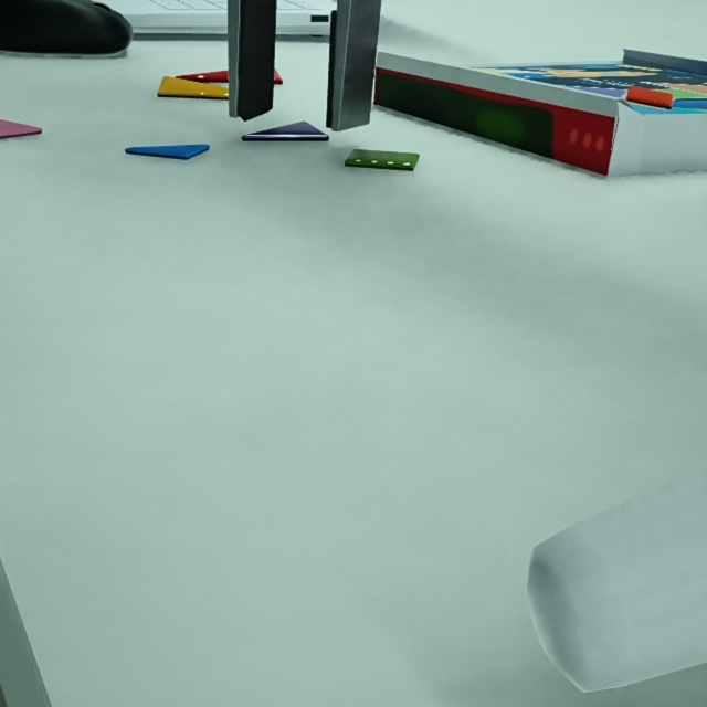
Question: does the blue tangram small triangle seen at [186, 150] sit further than 100 centimetres away from the lens
Answer: Nope.

Question: what is distance of the dark blue tangram triangle seen at [284, 134] to the camera
(in cm) Write numbers in words.
Answer: Eighty-eight centimetres.

Question: Need depth of the pink tangram small triangle seen at [17, 130] from the camera. (in cm) Write numbers in words.
Answer: Eighty-six centimetres.

Question: Estimate the distance between the camera and the green tangram square seen at [375, 160]. (in cm) Write numbers in words.
Answer: Eighty-three centimetres.

Question: Would point [392, 449] be farther from the viewpoint than the yellow tangram large triangle seen at [206, 93]?
Answer: Nope.

